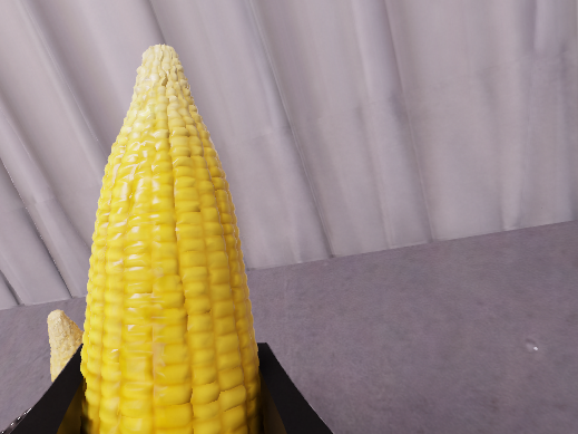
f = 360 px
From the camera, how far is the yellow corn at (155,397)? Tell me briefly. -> About 9.0 centimetres from the camera.
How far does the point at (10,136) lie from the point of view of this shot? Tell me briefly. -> I'd estimate 45.6 centimetres.
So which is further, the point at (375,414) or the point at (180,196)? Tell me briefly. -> The point at (375,414) sits farther back.
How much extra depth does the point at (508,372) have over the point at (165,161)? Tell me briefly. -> Roughly 31.5 centimetres farther from the camera.
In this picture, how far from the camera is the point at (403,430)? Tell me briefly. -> Looks like 38.2 centimetres.
